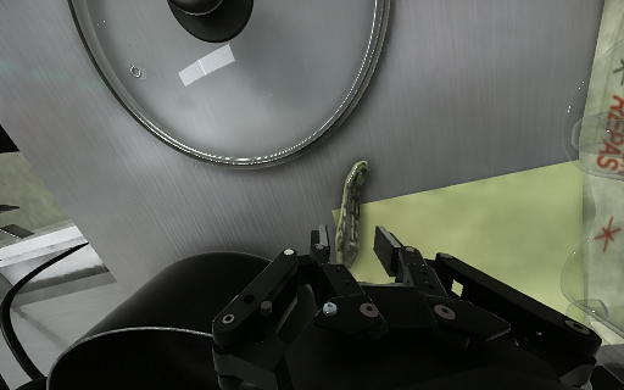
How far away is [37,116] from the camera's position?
187mm

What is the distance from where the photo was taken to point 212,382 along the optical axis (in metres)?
0.28

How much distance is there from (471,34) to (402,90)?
61 mm

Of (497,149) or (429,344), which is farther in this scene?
(497,149)

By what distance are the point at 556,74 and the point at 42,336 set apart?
2.253ft

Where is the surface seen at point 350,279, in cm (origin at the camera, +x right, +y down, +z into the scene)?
(1.6, 3.6, 8.4)

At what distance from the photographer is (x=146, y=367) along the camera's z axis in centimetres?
24.0

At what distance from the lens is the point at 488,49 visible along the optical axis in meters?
0.15

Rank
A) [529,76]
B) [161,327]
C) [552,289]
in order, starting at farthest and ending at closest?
[552,289] > [529,76] > [161,327]

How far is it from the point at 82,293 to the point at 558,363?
437mm

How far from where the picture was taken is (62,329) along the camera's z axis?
0.28 meters

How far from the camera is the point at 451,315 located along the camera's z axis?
63mm

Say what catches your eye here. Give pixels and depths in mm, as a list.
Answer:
- black cable (4,322): 261 mm

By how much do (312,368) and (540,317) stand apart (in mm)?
86

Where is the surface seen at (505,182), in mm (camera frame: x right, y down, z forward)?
(183, -12, 185)

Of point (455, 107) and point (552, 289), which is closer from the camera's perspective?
point (455, 107)

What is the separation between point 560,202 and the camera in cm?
19.0

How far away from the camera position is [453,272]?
10.0 centimetres
